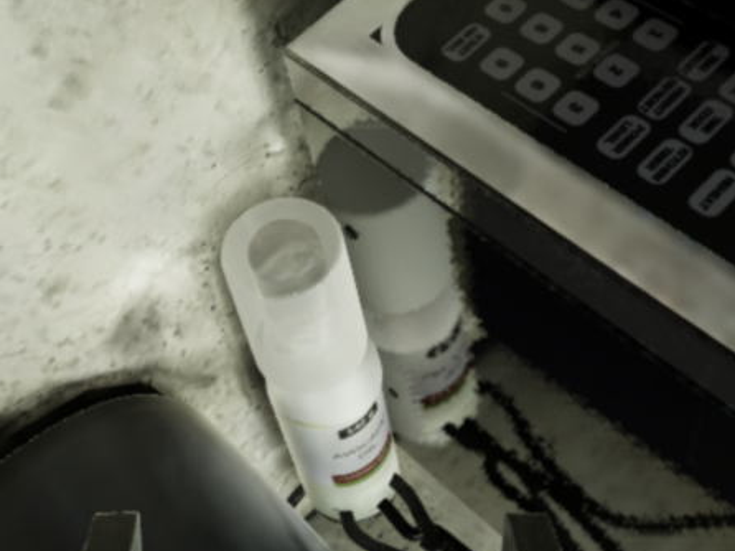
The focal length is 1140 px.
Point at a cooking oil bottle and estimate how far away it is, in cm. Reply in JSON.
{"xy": [285, 258], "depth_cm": 45.1}
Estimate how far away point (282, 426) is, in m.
0.55
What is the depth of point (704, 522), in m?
0.38
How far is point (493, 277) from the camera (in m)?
0.38
